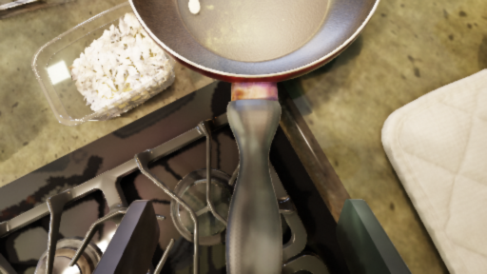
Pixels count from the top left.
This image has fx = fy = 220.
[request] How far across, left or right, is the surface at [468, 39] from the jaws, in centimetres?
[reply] Maybe 19.9 centimetres to the right.
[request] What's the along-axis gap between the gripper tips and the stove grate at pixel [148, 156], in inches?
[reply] It's 7.7 inches.
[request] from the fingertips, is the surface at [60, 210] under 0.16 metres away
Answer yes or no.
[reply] no
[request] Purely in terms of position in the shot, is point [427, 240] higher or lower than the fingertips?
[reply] In the shot, point [427, 240] appears lower than the fingertips.
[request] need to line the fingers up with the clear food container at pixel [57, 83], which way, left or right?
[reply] Left, that's it.
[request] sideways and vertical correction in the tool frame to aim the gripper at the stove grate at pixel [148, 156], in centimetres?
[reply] It's 14.0 centimetres to the left and 12.2 centimetres down.
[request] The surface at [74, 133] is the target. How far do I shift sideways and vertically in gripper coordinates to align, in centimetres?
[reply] The in-plane displacement from the gripper axis to the surface at [74, 133] amounts to 28.3 centimetres to the left and 11.7 centimetres down.
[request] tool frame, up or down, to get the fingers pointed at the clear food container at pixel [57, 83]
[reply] The gripper should go down.
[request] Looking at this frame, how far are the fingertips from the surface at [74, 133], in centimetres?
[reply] Approximately 39.7 centimetres.
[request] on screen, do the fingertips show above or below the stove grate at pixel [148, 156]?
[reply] The fingertips appear below the stove grate at pixel [148, 156] in the photo.
